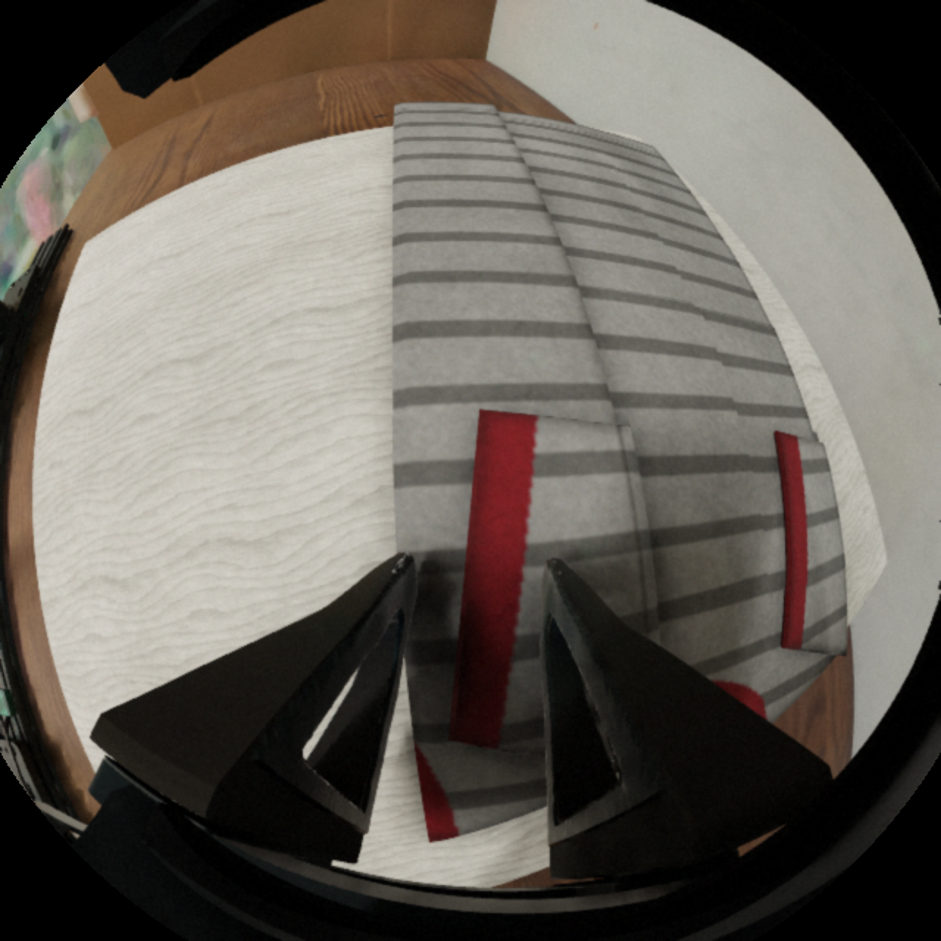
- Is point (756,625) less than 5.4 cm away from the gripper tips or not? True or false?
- false
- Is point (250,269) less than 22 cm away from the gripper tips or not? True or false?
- true
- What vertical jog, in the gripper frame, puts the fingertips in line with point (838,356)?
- 6.0 cm up
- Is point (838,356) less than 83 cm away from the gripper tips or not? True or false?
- true
